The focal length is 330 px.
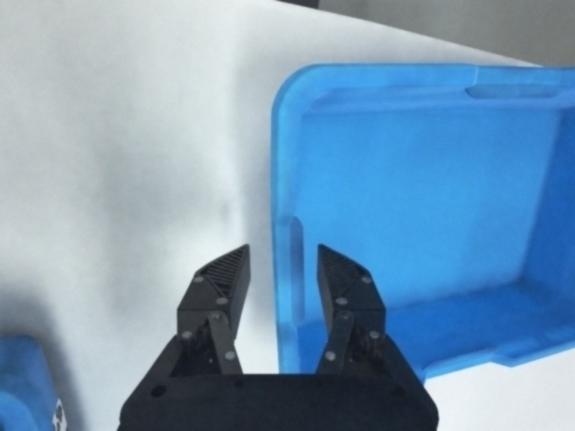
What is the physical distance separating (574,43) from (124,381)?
1688 mm

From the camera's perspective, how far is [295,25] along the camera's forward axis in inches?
8.77

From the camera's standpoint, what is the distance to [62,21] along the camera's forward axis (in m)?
0.188

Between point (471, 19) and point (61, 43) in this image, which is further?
point (471, 19)

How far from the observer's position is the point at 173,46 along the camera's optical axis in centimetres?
20.7

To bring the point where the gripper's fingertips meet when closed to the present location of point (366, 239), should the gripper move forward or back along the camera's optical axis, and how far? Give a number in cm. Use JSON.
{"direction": "forward", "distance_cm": 7.3}

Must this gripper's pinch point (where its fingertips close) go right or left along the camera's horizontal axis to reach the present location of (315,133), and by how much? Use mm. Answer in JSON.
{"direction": "right", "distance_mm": 24}

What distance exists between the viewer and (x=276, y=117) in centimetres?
16.2

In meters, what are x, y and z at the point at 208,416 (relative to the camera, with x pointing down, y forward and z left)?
(0.052, 0.085, 0.020)

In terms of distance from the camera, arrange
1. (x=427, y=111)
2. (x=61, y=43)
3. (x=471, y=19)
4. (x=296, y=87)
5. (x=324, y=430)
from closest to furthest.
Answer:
(x=324, y=430)
(x=296, y=87)
(x=61, y=43)
(x=427, y=111)
(x=471, y=19)

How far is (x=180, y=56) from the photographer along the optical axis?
21.0 centimetres

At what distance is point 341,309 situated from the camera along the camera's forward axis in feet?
0.485

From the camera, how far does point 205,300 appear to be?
15.4cm

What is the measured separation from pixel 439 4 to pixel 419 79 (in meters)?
1.093

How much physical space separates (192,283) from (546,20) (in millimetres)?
1529

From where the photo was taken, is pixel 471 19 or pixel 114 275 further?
pixel 471 19

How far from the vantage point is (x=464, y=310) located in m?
0.329

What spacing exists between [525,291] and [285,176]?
334 mm

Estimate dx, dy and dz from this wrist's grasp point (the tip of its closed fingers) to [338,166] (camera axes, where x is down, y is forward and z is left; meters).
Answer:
(-0.069, 0.042, -0.043)

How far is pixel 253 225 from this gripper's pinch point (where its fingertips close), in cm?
5.3

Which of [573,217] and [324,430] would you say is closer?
[324,430]

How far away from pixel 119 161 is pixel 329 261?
0.153 meters

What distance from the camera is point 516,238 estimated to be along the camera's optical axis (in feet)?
1.138

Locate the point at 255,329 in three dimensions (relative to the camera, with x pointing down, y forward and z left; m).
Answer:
(0.102, 0.295, 0.029)

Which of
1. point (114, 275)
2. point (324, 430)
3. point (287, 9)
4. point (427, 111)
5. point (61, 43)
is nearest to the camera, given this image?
point (324, 430)

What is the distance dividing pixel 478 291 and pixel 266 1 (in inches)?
13.41

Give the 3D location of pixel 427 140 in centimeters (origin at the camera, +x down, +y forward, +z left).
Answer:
(-6.3, 27.7, -11.8)
